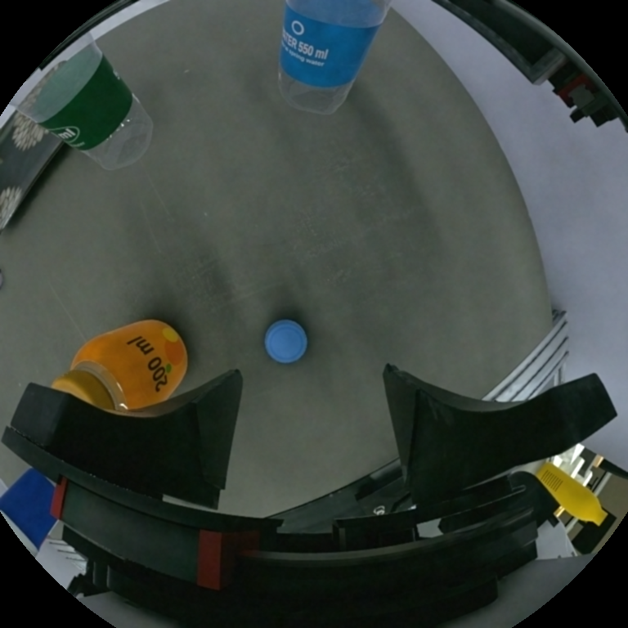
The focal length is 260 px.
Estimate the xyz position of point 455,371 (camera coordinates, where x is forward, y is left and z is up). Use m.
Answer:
(0.240, -0.150, -0.061)

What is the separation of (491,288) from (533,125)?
248 millimetres

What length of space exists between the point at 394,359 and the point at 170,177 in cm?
25.9

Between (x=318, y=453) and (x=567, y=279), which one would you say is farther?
(x=567, y=279)

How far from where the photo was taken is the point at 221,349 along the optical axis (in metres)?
0.200

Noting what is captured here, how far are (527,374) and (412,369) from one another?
0.694 feet

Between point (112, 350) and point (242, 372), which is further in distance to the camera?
point (242, 372)

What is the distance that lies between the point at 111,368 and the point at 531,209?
504 millimetres

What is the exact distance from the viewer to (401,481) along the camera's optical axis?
0.747ft

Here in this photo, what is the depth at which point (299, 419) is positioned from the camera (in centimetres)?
21.9

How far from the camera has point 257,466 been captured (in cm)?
22.0

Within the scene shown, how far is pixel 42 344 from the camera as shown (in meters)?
0.166

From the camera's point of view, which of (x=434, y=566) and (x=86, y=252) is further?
(x=86, y=252)

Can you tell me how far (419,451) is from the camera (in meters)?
0.092

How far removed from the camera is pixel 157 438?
61mm

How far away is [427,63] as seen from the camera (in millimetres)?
188

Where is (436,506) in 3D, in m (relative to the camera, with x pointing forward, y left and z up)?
(0.055, -0.037, -0.058)
